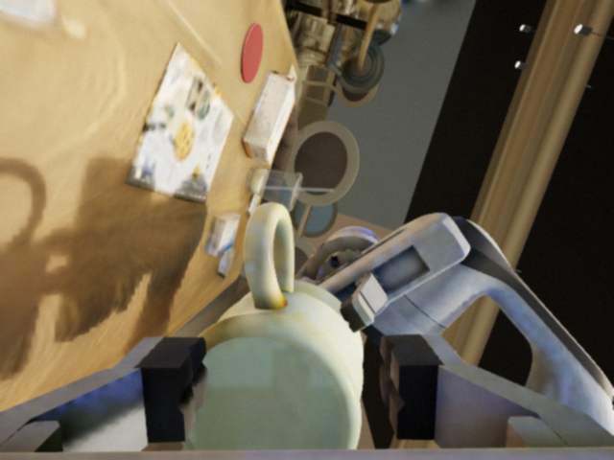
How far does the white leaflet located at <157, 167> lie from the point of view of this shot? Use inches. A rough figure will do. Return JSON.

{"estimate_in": 15}

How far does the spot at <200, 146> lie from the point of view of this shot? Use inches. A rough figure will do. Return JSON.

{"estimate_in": 18}

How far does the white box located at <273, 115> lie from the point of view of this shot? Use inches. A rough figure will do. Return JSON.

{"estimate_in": 25}

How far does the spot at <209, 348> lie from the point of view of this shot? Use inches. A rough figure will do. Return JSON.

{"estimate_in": 6}

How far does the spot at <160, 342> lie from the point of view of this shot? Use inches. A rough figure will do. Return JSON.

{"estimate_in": 3}

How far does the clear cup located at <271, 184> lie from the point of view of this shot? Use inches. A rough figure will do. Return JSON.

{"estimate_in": 29}

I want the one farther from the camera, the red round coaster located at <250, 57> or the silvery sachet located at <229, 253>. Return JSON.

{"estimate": "silvery sachet"}

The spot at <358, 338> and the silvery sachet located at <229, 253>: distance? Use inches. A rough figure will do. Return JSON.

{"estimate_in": 24}

